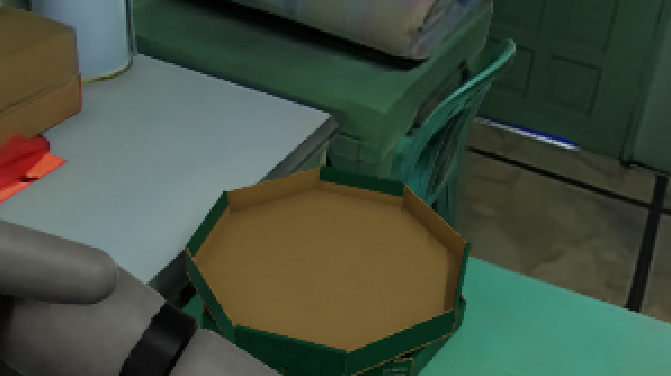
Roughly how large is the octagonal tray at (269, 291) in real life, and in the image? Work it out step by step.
Actual size ≈ 33.0 cm
Opposite edges: (189, 243), (458, 298)
Size in pixels = √((458 - 189)² + (298 - 243)²) = 275 px
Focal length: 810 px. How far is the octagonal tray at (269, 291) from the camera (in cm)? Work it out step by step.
Distance from the camera = focal length × actual size / size in pixels = 810 × 33.0 / 275 = 97.2 cm
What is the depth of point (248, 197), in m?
1.074
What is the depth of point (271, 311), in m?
0.916
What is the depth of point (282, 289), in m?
0.950
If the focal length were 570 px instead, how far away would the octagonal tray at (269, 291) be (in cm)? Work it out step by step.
Distance from the camera = focal length × actual size / size in pixels = 570 × 33.0 / 275 = 68.4 cm
